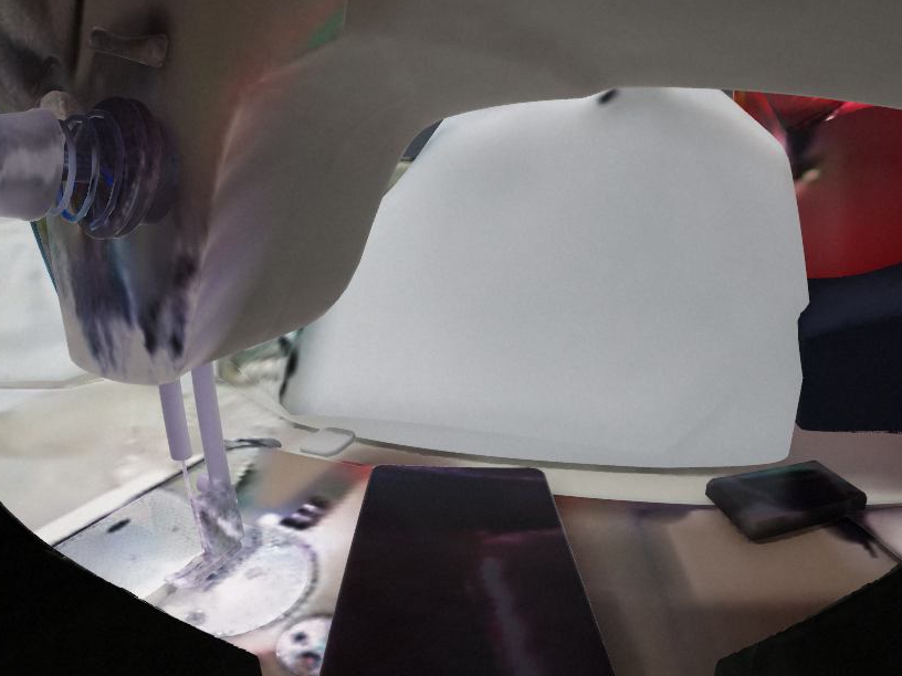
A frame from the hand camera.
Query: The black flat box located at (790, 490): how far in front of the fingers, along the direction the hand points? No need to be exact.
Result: About 4 inches
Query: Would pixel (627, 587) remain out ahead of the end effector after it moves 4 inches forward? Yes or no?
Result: No
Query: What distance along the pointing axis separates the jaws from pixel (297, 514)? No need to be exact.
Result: About 4 inches
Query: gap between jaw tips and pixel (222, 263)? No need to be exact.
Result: About 3 inches
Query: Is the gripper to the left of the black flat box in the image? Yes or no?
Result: Yes
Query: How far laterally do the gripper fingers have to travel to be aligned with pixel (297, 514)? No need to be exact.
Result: Left by 3 inches
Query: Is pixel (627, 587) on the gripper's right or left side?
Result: Right
